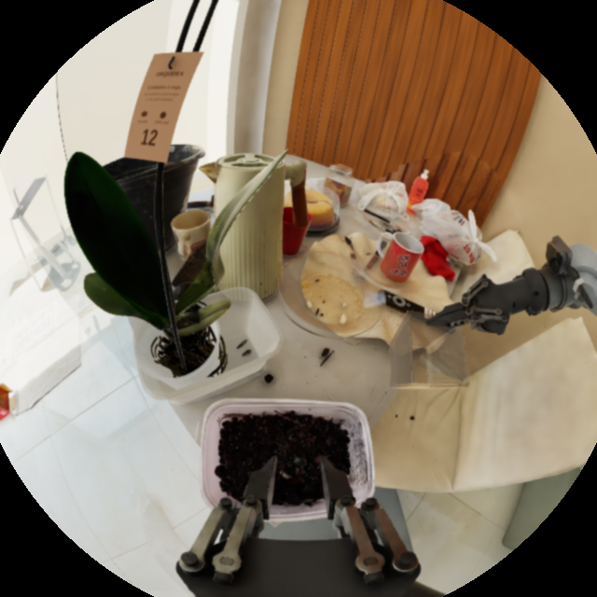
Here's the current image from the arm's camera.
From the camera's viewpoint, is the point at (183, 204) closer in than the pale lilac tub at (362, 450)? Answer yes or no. no
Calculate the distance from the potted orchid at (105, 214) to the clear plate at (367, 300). About 18.7 inches, straight-line.
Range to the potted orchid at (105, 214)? Roughly 7.1 inches from the viewpoint.
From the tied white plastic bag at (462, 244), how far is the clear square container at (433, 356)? 18.1 inches
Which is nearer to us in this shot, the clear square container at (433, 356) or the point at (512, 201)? The clear square container at (433, 356) is closest.
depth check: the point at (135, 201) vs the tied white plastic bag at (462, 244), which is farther The more distant is the tied white plastic bag at (462, 244).
